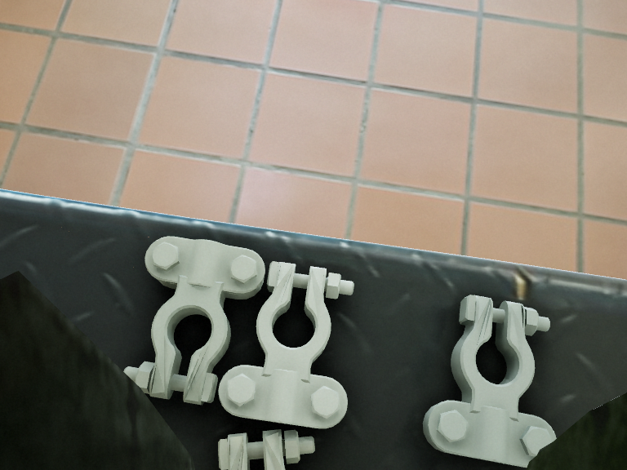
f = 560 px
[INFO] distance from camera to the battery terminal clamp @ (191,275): 0.2 m
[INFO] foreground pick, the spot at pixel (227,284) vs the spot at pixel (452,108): the spot at pixel (227,284)
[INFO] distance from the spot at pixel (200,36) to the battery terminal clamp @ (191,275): 1.4 m
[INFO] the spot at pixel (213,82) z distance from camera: 1.4 m
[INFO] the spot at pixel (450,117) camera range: 1.4 m
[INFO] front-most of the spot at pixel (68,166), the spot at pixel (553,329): the spot at pixel (553,329)
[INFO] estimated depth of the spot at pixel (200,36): 1.5 m
